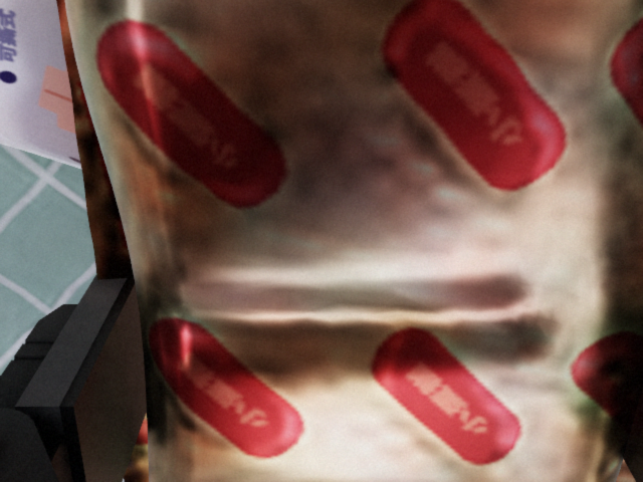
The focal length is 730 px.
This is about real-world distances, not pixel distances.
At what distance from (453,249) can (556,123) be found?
0.019 metres

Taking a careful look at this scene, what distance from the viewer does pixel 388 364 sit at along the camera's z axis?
0.312 feet

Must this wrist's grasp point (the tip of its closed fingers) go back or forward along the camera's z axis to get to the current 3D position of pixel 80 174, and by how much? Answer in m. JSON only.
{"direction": "forward", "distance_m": 0.171}

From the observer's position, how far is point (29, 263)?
30.3 centimetres

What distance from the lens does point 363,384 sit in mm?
96

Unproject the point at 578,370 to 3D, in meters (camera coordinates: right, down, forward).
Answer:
(0.034, 0.017, 0.096)

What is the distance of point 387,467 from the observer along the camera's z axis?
0.334ft

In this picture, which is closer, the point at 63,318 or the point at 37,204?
the point at 63,318

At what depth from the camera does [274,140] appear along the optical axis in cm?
8.2

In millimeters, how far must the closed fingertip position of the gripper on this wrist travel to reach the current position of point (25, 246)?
221

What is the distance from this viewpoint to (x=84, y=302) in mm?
104

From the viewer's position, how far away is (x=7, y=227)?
296 mm

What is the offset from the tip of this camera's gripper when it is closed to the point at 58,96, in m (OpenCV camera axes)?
(-0.092, -0.059, 0.112)

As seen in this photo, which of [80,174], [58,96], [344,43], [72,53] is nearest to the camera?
[344,43]

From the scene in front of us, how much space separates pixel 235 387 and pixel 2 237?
0.235 m

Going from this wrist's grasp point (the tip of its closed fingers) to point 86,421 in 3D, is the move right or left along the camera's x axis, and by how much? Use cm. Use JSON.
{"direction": "left", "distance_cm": 3.6}

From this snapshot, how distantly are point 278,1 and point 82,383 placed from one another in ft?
0.160

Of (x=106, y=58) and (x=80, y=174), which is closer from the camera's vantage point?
(x=106, y=58)

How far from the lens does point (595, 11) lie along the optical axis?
76 mm

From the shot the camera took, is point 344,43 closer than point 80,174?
Yes

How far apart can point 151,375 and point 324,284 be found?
0.029 meters

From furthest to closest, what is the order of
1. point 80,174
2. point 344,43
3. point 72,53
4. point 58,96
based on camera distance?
point 80,174 > point 58,96 > point 72,53 > point 344,43

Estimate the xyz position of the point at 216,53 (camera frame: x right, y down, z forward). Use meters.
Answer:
(-0.011, -0.020, 0.077)

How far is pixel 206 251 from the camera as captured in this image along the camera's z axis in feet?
0.287

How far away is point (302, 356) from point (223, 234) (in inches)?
0.79

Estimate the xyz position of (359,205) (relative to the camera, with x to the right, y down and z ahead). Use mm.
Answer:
(4, -4, 85)
